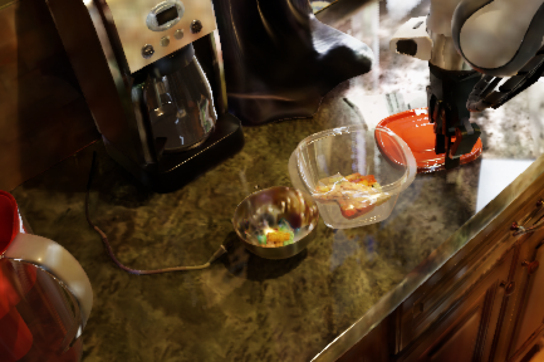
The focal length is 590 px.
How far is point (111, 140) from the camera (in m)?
1.036
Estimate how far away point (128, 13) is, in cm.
78.7
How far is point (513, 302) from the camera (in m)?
1.206
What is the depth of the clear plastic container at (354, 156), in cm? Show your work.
True span ≈ 17.4 cm
Edge pixels: (295, 190), (415, 160)
Span in the image = √((415 - 295)² + (190 - 160)²) = 124 px
Distance = focal length · true span / span in the image = 590 · 17.4 / 124 = 82.8 cm
